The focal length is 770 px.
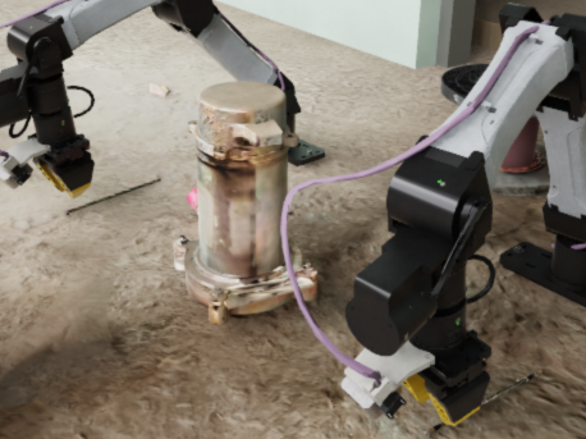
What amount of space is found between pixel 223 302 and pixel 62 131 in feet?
1.346

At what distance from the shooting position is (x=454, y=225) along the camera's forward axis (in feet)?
2.148

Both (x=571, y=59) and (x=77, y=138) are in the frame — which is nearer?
(x=571, y=59)

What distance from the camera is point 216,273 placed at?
950mm

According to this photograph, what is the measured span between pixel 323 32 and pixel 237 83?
4.389 feet

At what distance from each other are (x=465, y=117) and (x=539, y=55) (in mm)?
106

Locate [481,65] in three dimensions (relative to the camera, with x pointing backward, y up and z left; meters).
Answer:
(-1.440, 0.288, -0.357)

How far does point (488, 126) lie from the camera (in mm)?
686

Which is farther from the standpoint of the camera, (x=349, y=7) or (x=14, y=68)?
(x=349, y=7)

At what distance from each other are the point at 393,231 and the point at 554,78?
21.9 centimetres

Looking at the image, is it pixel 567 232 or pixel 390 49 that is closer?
pixel 567 232

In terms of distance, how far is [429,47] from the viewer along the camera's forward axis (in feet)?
6.390

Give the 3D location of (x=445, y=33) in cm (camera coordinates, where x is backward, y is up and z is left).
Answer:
(-192.8, 46.9, -38.9)

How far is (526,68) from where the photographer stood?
0.713 m

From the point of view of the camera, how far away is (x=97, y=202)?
4.152 feet

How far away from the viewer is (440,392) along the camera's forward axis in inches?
29.29

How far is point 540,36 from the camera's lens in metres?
0.730
